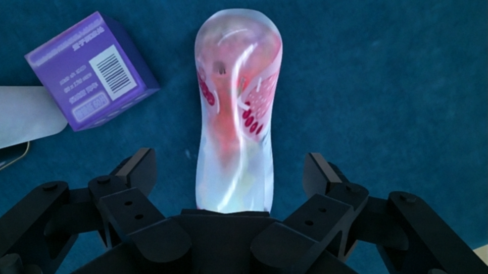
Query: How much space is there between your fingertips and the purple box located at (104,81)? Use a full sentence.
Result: The purple box located at (104,81) sits 12.3 cm from the gripper's fingertips.
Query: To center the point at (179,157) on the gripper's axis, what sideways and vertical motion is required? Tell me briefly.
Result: Move 5.3 cm to the left and 3.9 cm down.
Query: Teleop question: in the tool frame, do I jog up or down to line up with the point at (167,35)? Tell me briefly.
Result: Go up.
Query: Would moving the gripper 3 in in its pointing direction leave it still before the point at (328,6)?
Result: Yes.
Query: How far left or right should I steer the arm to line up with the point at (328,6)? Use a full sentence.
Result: Lining my fingers up with the point at (328,6) takes a sideways move of 8.3 cm to the right.
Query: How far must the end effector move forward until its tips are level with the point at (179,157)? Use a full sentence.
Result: Moving straight along its axis, the tool tip reaches the level of the point at (179,157) after 9.7 cm.
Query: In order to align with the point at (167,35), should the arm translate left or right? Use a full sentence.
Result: To bring the tool in line with the point at (167,35), nudge it left.
